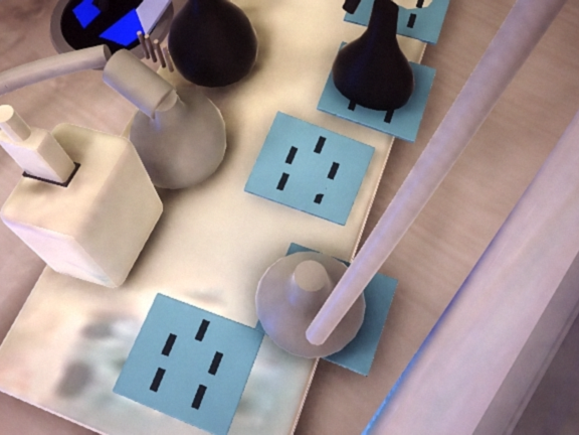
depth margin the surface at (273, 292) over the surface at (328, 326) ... 0.028 m
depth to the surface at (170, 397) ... 0.169 m
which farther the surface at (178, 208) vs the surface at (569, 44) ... The surface at (569, 44)
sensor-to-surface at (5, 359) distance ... 0.173 m
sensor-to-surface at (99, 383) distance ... 0.171 m
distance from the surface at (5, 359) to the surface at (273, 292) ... 0.091 m
